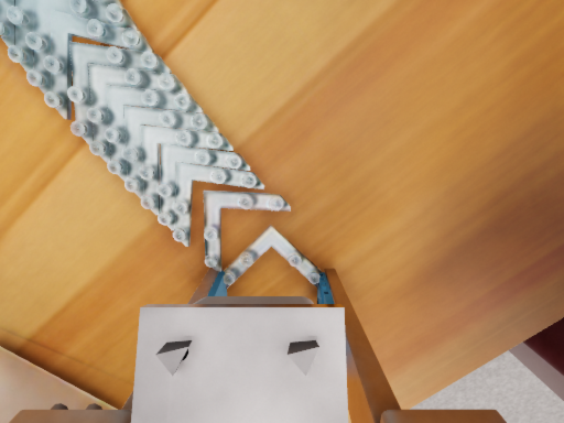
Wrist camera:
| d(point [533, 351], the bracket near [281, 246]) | 24.7 centimetres. |
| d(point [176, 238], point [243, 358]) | 10.3 centimetres. |
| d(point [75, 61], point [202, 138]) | 6.0 centimetres. |
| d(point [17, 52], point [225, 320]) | 14.5 centimetres. |
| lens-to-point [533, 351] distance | 21.4 centimetres. |
